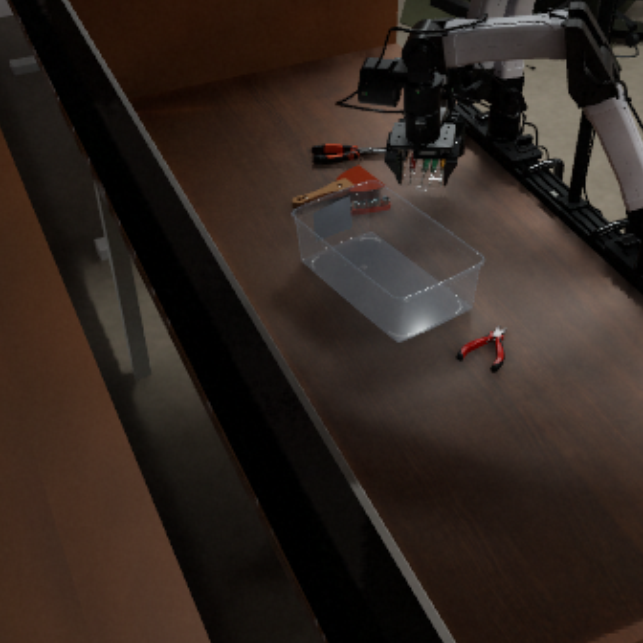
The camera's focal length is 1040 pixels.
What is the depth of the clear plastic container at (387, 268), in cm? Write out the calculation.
Actual size ~ 20.1 cm
Opposite edges: (348, 300), (421, 212)
Size in the image = sqrt((421 - 348)**2 + (300 - 212)**2) = 114 px
Depth = focal length * actual size / size in the image = 1040 * 20.1 / 114 = 183.4 cm
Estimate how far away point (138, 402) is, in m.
2.65
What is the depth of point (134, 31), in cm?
222.3
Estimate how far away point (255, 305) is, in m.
1.74
